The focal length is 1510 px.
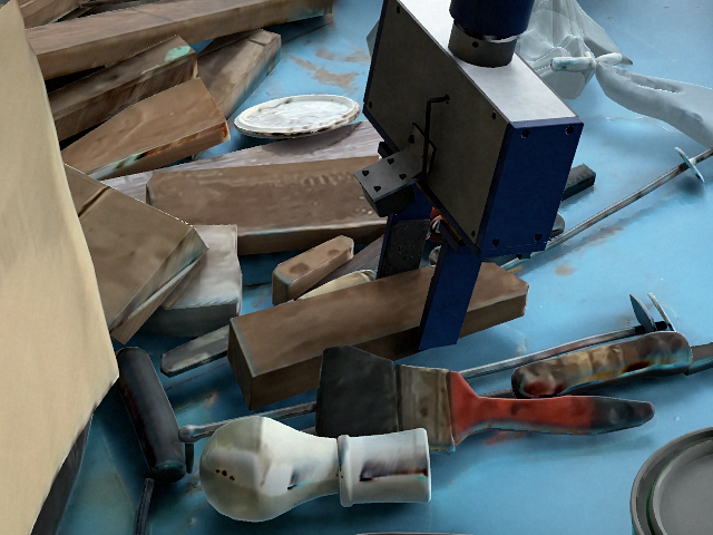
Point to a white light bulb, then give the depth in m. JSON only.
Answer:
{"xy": [253, 479], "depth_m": 0.798}

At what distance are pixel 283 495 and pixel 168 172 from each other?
30.1 cm

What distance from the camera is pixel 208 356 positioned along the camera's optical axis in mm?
921

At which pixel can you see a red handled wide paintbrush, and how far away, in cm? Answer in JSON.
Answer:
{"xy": [372, 395], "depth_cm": 85.8}

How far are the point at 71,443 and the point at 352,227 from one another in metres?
0.343

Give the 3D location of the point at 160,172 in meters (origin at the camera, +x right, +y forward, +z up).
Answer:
(-0.137, 1.062, 0.067)

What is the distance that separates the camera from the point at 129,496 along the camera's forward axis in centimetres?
86.1

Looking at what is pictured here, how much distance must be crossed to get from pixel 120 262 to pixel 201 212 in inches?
3.74

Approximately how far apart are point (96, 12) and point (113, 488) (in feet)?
1.527

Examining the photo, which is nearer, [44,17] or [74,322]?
[74,322]

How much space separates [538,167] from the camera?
0.789m

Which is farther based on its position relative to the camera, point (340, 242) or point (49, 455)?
point (340, 242)

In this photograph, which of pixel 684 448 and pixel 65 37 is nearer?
pixel 684 448

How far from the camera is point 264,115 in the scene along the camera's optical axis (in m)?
1.133

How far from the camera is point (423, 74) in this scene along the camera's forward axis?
842 mm

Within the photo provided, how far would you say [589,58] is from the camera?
1.132 meters

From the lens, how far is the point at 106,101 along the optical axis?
1.094 metres

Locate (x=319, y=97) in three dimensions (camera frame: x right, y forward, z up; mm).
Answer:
(-28, 1154, 130)

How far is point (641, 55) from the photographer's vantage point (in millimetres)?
1218
